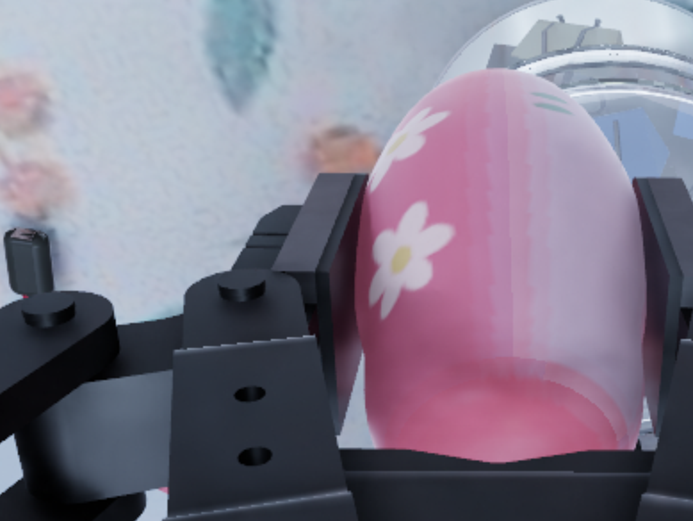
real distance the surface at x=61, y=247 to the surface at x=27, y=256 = 1.0 cm
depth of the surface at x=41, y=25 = 27.4 cm
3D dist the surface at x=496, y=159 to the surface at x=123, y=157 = 17.5 cm
